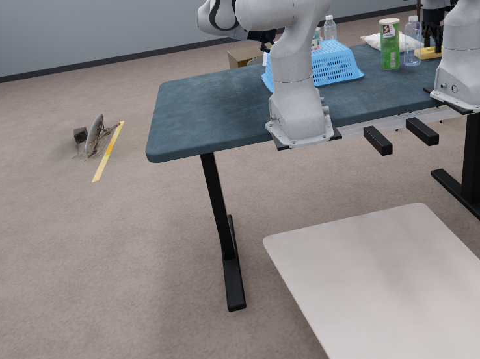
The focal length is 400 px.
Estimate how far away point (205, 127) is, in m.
1.22
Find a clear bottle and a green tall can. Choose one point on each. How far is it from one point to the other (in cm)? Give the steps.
Clear bottle: pixel (412, 60), depth: about 144.0 cm
Green tall can: pixel (391, 34), depth: about 139.0 cm
Difference across the image: about 12.1 cm
Depth difference = 144.0 - 139.0 = 5.0 cm
Distance = sqrt(difference across the image^2 + depth difference^2) = sqrt(12.1^2 + 5.0^2) = 13.1 cm
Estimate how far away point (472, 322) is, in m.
1.13
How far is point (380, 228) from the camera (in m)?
1.52
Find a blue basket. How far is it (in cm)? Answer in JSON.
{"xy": [336, 48], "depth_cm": 145.1}
